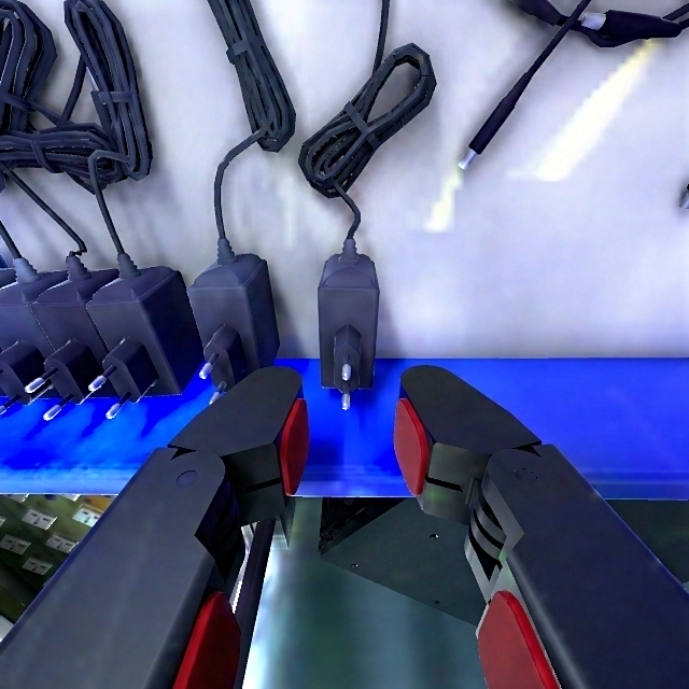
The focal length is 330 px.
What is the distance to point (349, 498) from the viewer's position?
2.025ft

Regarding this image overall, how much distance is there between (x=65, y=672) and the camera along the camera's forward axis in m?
0.061

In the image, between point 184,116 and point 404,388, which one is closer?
point 404,388

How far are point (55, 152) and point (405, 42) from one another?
0.635ft

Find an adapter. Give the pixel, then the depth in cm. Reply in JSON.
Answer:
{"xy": [346, 277], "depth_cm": 17.7}

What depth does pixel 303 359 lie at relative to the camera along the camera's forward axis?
0.260 metres

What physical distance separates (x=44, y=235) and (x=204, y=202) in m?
0.110

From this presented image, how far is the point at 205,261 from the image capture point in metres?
0.222

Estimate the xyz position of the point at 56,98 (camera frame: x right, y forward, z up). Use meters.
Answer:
(-0.153, 0.178, 0.131)

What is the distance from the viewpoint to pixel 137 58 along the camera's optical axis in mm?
169

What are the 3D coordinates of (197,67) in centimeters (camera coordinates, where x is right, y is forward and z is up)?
(-7.5, 17.0, 14.1)

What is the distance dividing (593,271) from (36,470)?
0.349 metres

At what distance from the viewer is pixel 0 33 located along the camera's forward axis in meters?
0.161

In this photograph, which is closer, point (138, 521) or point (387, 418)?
point (138, 521)

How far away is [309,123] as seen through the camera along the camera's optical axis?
18.1 centimetres

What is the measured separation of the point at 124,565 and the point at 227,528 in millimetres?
30

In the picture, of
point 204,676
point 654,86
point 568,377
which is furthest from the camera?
point 568,377

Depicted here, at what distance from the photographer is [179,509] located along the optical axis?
8.9 cm
